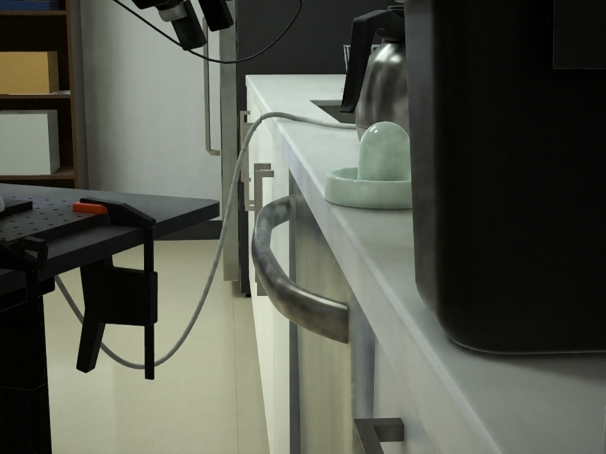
The spot at pixel (468,131) or the white cable at (280,114): which one is nearer the camera?

It's the spot at pixel (468,131).

What's the camera's distance to the spot at pixel (175,429)? Use millimetres.

Somewhere near 2444 mm.

Estimate the distance from the camera to the spot at pixel (68,203). Use millimetres.

I'd say 1134 mm.

distance from camera to the spot at pixel (12,283)? Use millimetres.

I'd estimate 858 mm.

